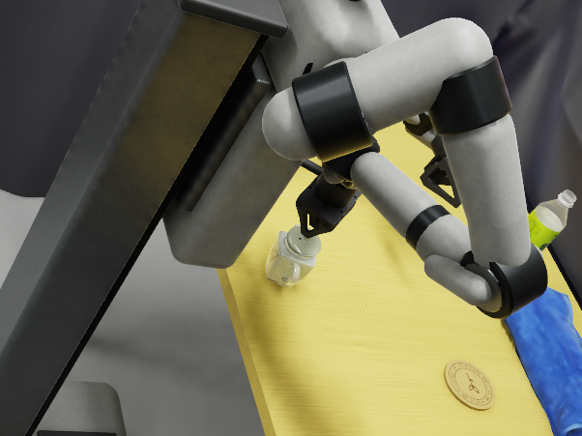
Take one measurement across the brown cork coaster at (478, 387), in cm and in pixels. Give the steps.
Actual span ~ 9.8 cm
Opposite edges: (447, 363), (490, 406)
Span in pixels = sqrt((490 - 447)**2 + (406 - 363)**2) = 61 px
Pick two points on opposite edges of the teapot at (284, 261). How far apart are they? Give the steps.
Actual span ~ 6.8 cm
Opposite edges: (270, 250), (304, 277)
Span in pixels = sqrt((304 - 270)**2 + (277 - 250)**2) = 43 px
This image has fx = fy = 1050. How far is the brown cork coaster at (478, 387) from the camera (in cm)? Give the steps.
Distance from the camera = focal length * actual span / span in pixels = 1050 * 9.8 / 61 = 168.7 cm
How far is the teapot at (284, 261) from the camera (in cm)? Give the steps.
Distance from the camera = focal length * actual span / span in pixels = 1050 * 6.8 / 43 = 166.0 cm
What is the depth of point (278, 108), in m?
1.113
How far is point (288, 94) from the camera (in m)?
1.118
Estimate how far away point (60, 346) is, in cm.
146.9
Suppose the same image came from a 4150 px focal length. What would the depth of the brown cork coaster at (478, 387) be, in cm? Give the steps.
Distance from the camera = focal length * actual span / span in pixels = 4150 * 9.8 / 61 = 666.7 cm
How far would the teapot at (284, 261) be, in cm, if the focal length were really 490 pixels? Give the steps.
Distance from the camera = focal length * actual span / span in pixels = 490 * 6.8 / 43 = 77.5 cm
